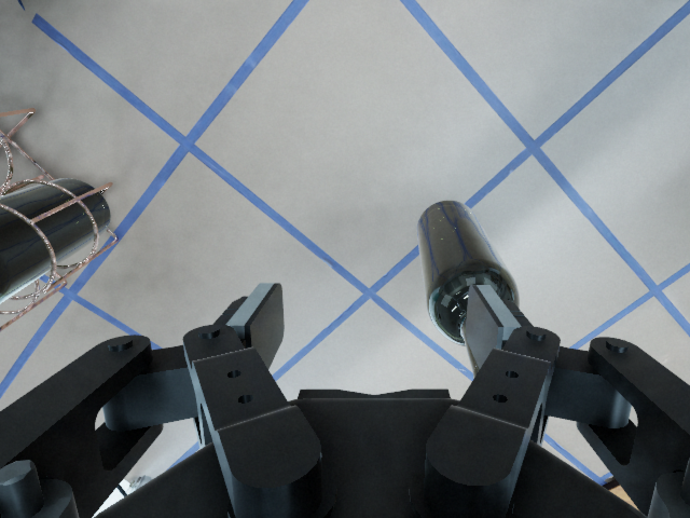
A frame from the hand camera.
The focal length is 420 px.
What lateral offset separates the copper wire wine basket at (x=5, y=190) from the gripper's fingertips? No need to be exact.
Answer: 33 centimetres to the left
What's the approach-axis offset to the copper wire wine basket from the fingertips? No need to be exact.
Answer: roughly 25 centimetres
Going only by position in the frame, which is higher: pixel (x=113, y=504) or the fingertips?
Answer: the fingertips
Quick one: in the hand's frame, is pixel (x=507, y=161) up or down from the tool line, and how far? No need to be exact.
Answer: 3 centimetres up
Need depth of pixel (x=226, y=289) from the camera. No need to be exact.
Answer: roughly 49 centimetres
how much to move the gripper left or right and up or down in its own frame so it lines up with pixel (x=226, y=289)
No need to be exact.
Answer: 18 centimetres to the left; 11 centimetres down
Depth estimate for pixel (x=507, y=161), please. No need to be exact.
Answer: roughly 43 centimetres
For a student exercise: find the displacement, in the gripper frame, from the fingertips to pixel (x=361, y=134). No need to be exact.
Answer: 1 centimetre to the left; 6 centimetres up; 29 centimetres forward
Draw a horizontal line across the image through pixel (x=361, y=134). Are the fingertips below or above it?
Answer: below
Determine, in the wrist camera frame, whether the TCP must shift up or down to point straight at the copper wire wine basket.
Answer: up
